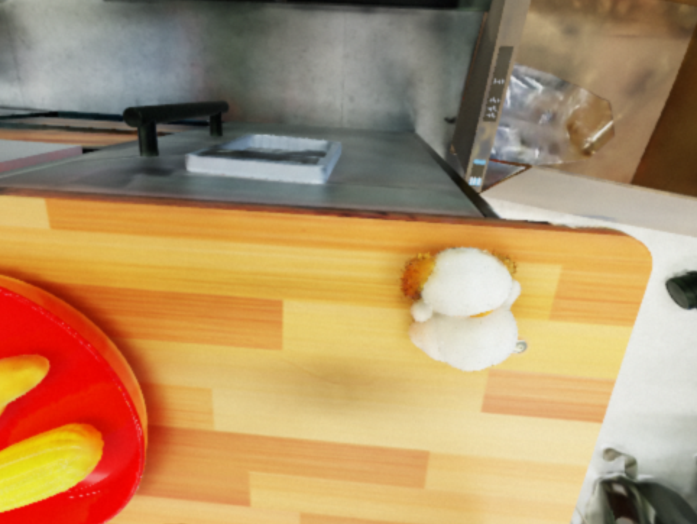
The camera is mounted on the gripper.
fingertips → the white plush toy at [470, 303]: 9 centimeters.
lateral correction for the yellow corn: 14 centimeters to the left.
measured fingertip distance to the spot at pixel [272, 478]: 15 centimeters.
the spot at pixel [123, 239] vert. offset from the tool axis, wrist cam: 5 centimeters up.
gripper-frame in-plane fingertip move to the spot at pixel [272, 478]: 4 centimeters to the left; 10 centimeters down.
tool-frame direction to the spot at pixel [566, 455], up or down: Down.
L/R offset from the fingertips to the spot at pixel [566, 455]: 13 centimeters to the right.
